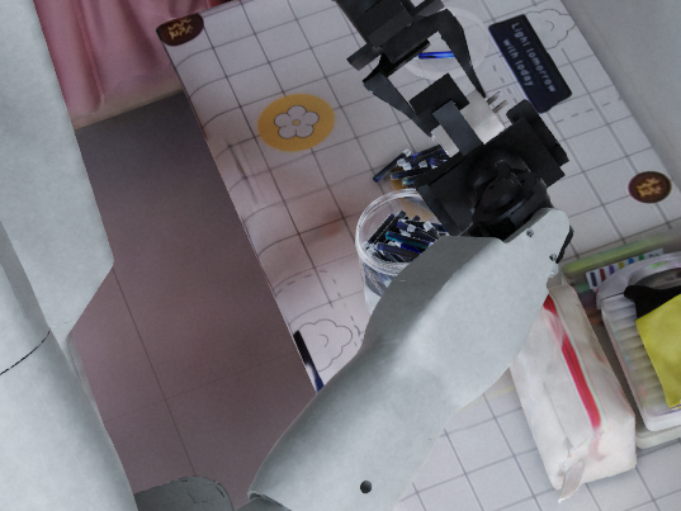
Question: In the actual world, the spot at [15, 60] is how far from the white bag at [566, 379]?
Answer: 0.64 metres.

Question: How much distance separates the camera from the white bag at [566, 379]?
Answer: 2.16 metres.

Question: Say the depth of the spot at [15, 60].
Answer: 1.80 metres.

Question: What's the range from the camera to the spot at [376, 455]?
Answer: 1.82 metres.

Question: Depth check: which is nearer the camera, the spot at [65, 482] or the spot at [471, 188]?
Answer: The spot at [65, 482].

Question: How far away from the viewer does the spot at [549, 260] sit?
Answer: 1.90 metres.

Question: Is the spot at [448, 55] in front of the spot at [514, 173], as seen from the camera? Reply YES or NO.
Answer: NO.

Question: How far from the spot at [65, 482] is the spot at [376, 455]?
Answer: 0.26 metres.

